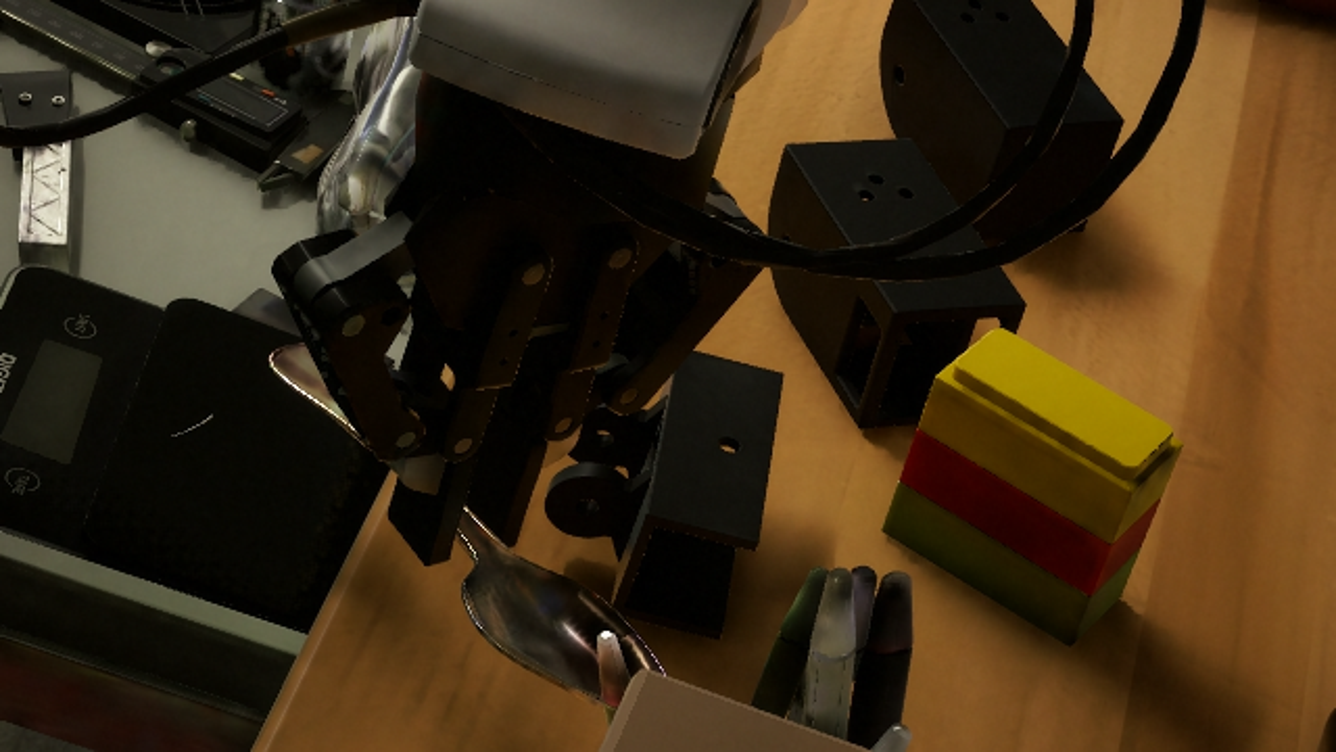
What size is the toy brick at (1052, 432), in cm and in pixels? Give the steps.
Physical span ≈ 6.9 cm
Edges: (945, 368), (1160, 497)
Span in pixels = √((1160 − 945)² + (497 − 368)²) = 251 px
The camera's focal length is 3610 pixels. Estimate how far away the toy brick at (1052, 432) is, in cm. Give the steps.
Distance = focal length × physical span ÷ span in pixels = 3610 × 6.9 ÷ 251 = 99.2 cm
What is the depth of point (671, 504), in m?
0.955
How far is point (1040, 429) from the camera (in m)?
0.980
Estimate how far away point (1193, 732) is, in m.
0.989
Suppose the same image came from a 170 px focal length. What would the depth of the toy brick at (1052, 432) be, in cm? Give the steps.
Distance = focal length × physical span ÷ span in pixels = 170 × 6.9 ÷ 251 = 4.7 cm
